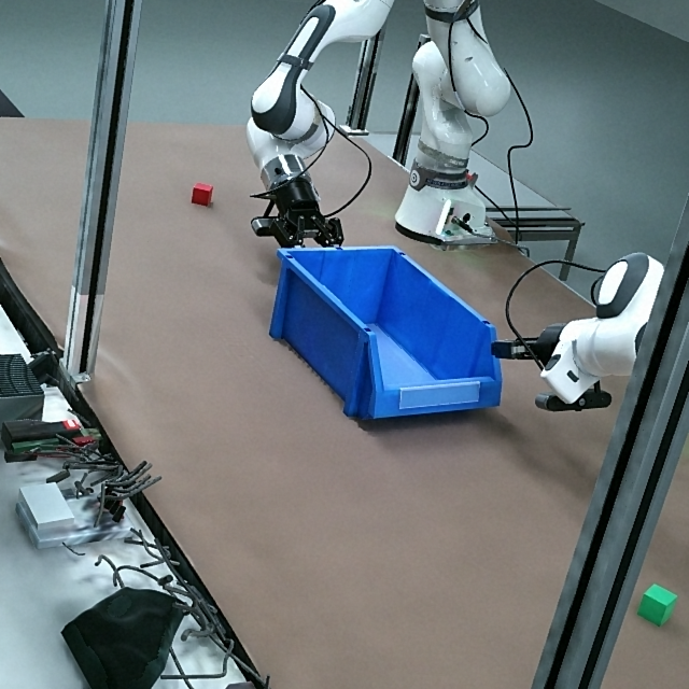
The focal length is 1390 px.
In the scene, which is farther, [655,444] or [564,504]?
[564,504]

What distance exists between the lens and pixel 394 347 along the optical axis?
250.4 centimetres

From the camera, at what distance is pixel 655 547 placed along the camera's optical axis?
2063 mm

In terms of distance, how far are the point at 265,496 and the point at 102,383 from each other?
1.160 feet

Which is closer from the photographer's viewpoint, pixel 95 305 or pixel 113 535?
pixel 113 535

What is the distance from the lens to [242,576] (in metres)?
1.79

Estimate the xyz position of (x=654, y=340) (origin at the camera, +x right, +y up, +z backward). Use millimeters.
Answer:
(231, 3, -1036)

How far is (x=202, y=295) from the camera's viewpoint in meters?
2.56

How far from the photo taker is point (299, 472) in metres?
2.06

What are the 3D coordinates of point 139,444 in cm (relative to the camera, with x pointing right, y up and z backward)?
(-30.0, -14.6, -203.9)

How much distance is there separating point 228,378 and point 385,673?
28.99 inches

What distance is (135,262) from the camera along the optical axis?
263.5 centimetres

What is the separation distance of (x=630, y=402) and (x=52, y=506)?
98.6cm

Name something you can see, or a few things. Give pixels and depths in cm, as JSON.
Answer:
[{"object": "green cube", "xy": [659, 603], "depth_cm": 186.8}, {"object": "blue plastic bin", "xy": [369, 318], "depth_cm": 257.0}]

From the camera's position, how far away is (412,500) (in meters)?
2.05

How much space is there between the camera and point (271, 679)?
1622mm

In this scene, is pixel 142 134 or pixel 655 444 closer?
pixel 655 444

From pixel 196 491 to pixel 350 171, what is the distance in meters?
1.56
